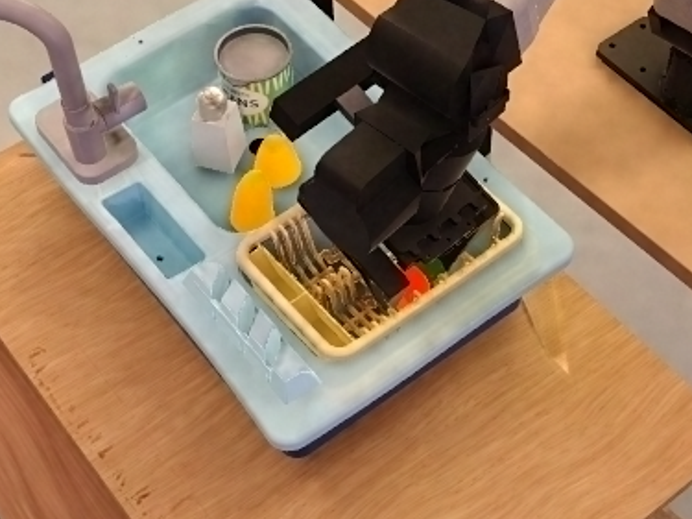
> Of the yellow dish rack at (283,300) and the spot at pixel (604,141), which one is farther from the camera?
The spot at pixel (604,141).
> Which is closer to the camera if you compare the gray faucet spout at (45,23) and the yellow toy food at (277,146)?
The gray faucet spout.
> From where this photo was taken, how far away is the spot at pixel (157,41)?
1.138 m.
> Check whether the distance from the camera to the salt shaker at (218,128) is below 0.4 m.
No.
> Is it the case that the spot at pixel (615,65) lies farther from the camera than the spot at pixel (390,355)?
Yes.
> Report the depth value at the spot at pixel (72,80).
0.979 m.
> For this image, determine the depth of the spot at pixel (611,143).
1.227 m.
> How far from the camera would you say the spot at pixel (214,185) is?
1.117 m.
